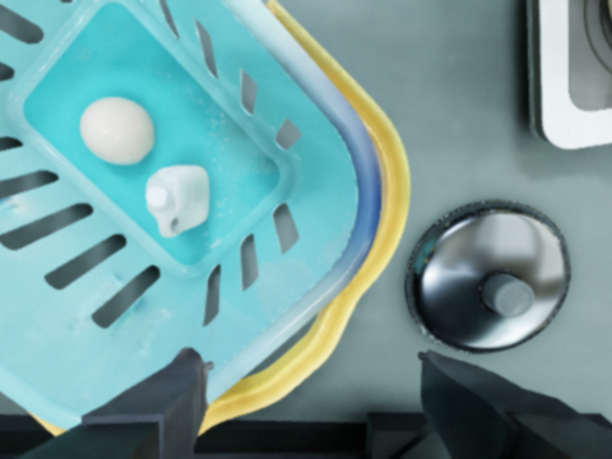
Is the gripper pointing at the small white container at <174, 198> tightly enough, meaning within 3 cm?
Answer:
no
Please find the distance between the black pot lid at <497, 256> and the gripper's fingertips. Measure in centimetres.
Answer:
Measured at the fingertips, my distance to the black pot lid at <497, 256> is 21.2 cm.
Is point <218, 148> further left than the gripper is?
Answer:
yes
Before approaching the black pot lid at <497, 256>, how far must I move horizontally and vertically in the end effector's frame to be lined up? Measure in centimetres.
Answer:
The in-plane displacement from the gripper axis to the black pot lid at <497, 256> amounts to 14.2 cm to the right and 4.3 cm down.
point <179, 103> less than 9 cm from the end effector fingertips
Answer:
no
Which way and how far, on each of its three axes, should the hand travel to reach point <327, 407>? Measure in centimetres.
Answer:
To bring the fingertips to point <327, 407>, the gripper must move 3.1 cm to the right, 17.9 cm down and 15.0 cm forward.
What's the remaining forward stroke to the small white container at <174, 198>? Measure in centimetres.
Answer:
The axial distance from the jaws to the small white container at <174, 198> is 11.7 cm.
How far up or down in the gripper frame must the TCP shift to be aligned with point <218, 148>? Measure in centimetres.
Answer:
Relative to where the jaws point in the wrist view, point <218, 148> is 2.6 cm up.
